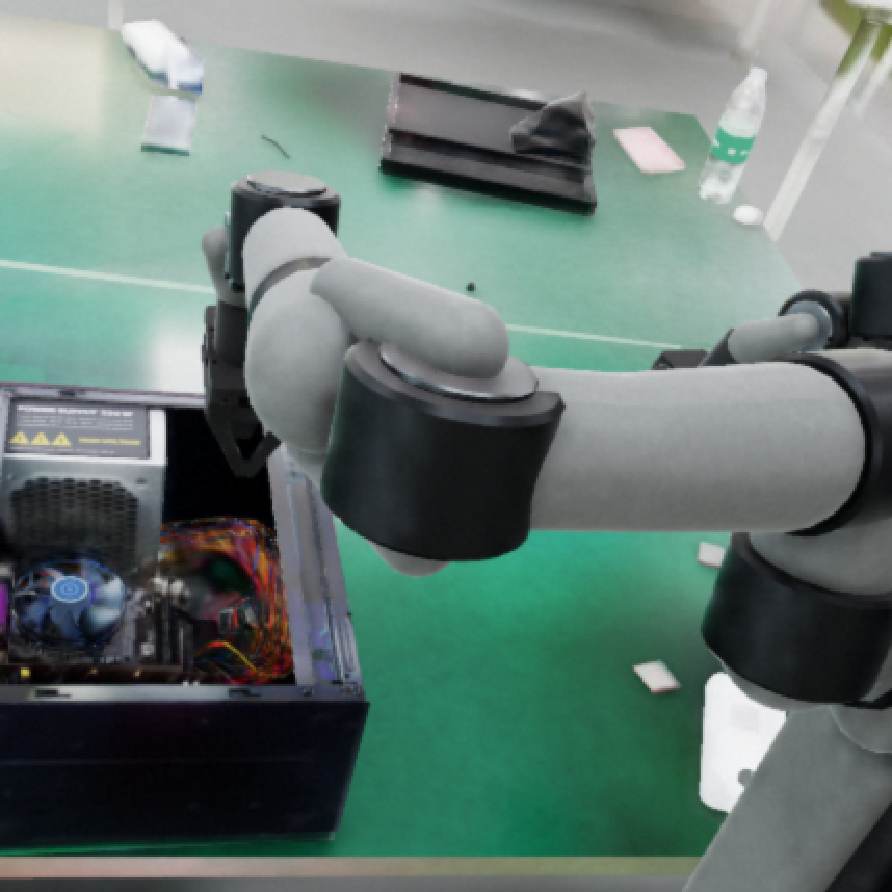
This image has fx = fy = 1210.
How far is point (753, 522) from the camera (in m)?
0.533
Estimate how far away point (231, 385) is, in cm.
82.3
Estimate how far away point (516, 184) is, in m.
1.866
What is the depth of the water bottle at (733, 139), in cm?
184.9
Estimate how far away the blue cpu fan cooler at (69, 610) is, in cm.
97.0
